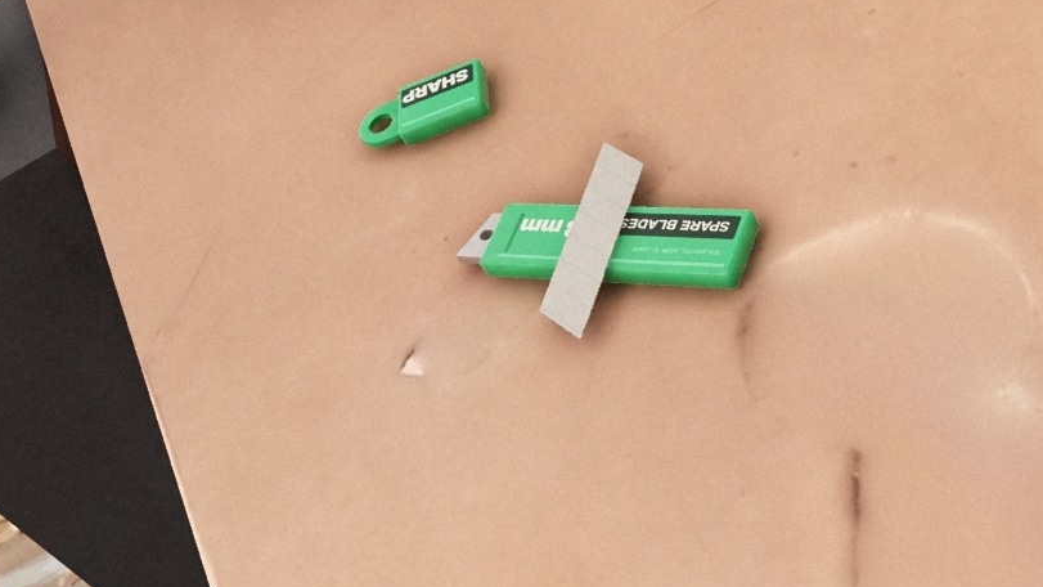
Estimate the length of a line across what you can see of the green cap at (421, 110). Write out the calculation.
Actual span ≈ 5.2 cm
Edges: (359, 135), (487, 84)
Apparent span = √((487 − 359)² + (135 − 84)²) = 138 px
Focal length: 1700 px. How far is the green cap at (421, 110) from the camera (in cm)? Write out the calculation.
Distance from the camera = focal length × actual span / apparent span = 1700 × 5.2 / 138 = 64.1 cm
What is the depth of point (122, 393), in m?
0.793
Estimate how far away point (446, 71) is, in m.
0.626
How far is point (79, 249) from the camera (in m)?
0.739
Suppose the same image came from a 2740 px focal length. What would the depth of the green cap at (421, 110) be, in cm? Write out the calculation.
Distance from the camera = focal length × actual span / apparent span = 2740 × 5.2 / 138 = 103.2 cm
